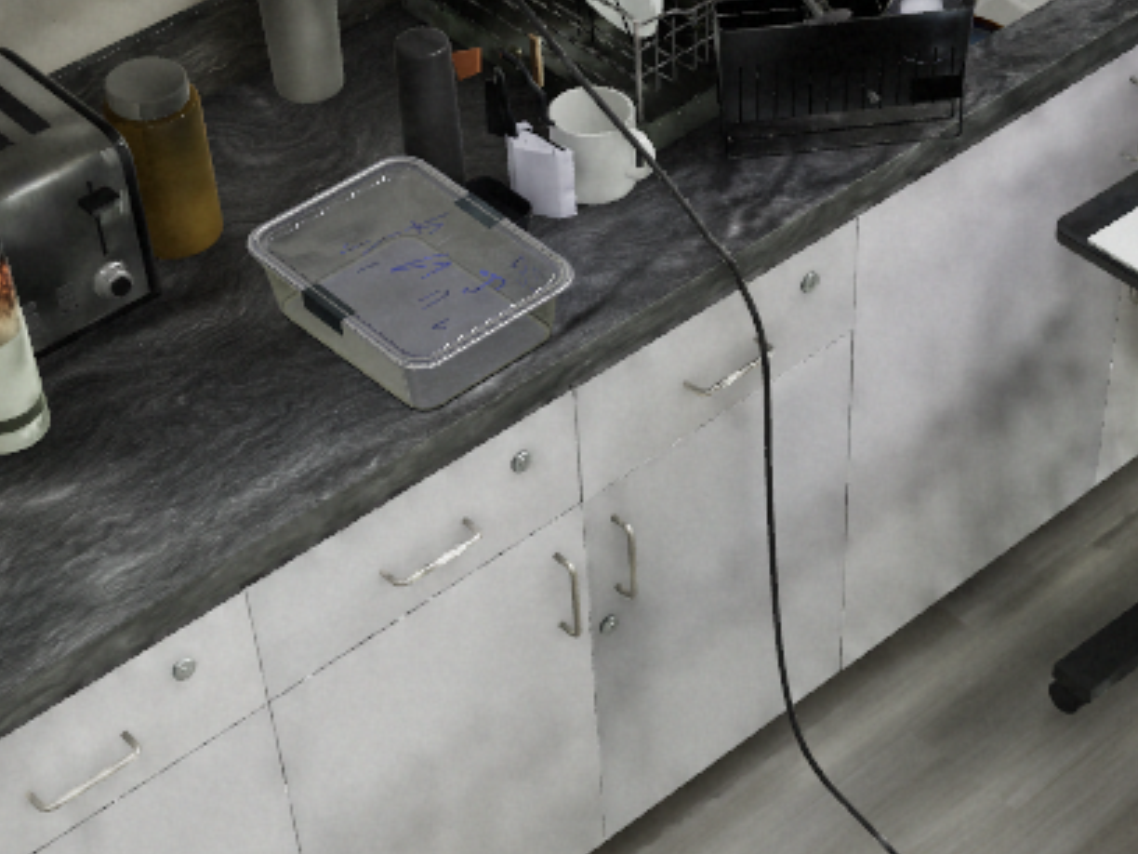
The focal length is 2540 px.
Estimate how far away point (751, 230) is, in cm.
257.3
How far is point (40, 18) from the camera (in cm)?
255.1
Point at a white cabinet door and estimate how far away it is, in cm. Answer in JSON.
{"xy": [461, 780], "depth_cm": 271.8}
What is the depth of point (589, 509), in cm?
261.7
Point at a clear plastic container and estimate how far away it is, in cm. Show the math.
Pixel: (439, 300)
Endpoints: (304, 201), (521, 358)
Apparent size = √((521 - 304)² + (358 - 201)²) = 268 px
True size ≈ 27.1 cm
Distance from the camera = focal length × true size / apparent size = 2540 × 27.1 / 268 = 256.8 cm
